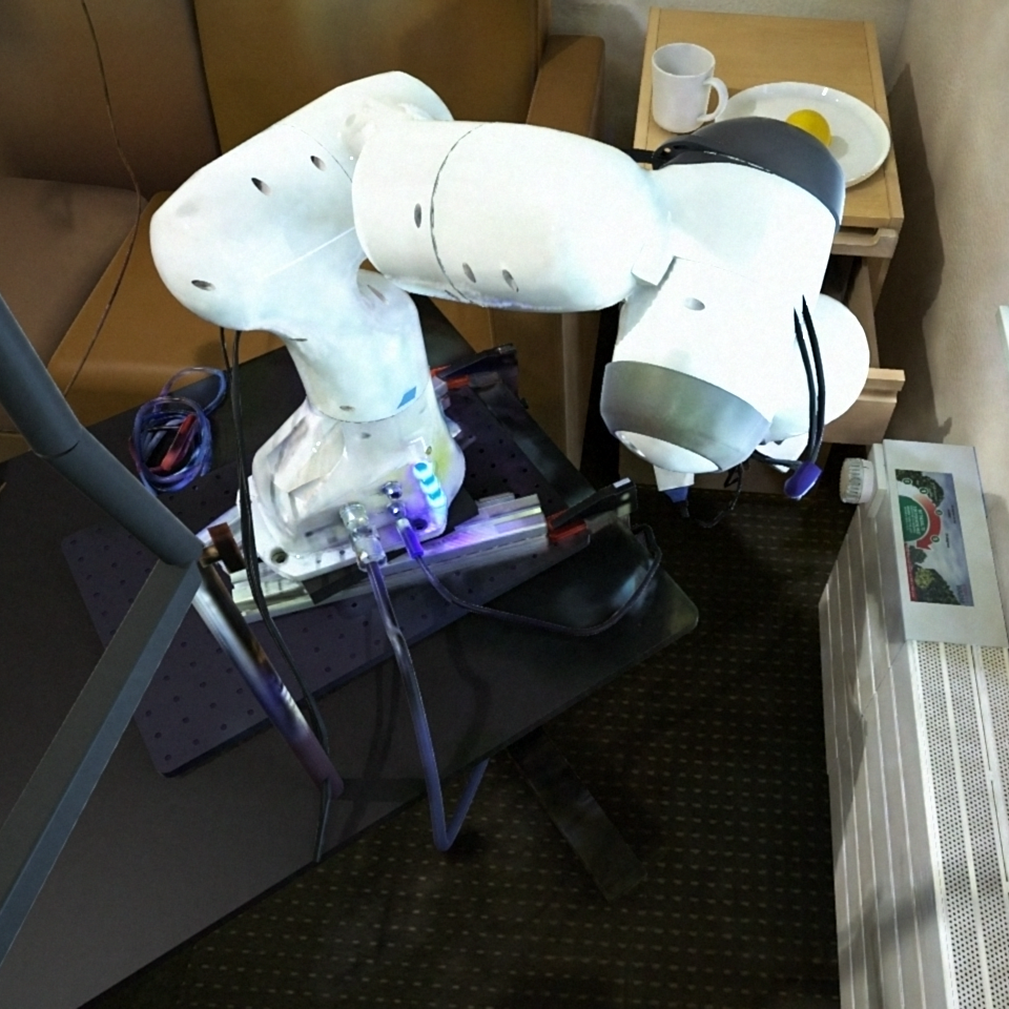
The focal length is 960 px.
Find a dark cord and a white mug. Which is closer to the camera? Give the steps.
Dark cord: pixel (476, 610), depth ~ 90.3 cm
White mug: pixel (670, 71), depth ~ 145.6 cm
Compare the depths: 90.3 < 145.6
Closer: dark cord
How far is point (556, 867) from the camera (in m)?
1.52
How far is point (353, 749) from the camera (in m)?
0.87
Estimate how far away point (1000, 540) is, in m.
1.16
